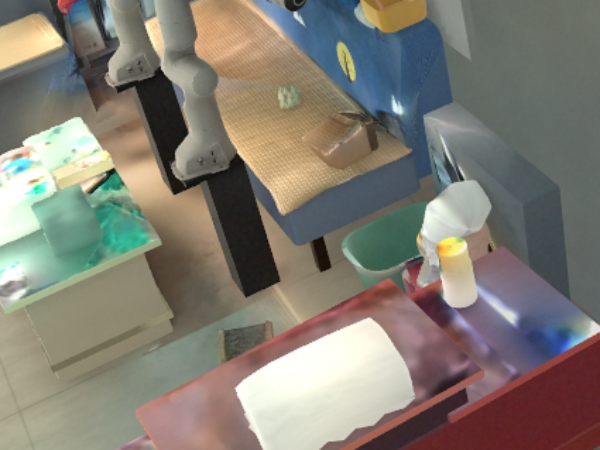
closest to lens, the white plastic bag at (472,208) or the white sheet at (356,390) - the white sheet
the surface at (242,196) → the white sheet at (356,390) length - 1.34 m
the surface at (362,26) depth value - 4.26 m
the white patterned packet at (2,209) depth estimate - 4.12 m
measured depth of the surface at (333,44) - 4.54 m
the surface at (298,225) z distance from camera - 4.15 m
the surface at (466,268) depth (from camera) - 3.39 m
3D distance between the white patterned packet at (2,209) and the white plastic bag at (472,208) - 1.56 m
